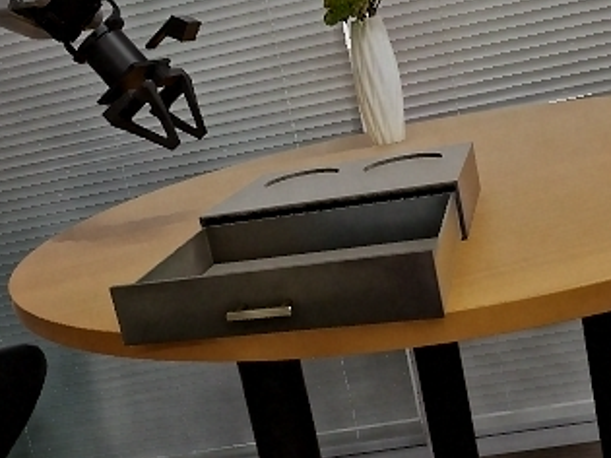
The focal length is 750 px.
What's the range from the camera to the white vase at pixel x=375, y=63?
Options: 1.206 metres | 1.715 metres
1.206 metres
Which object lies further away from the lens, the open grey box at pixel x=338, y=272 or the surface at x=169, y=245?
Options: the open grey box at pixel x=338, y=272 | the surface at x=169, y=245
the surface at x=169, y=245
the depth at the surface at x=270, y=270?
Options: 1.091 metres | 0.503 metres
0.503 metres
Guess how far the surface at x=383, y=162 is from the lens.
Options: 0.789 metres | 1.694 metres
0.789 metres
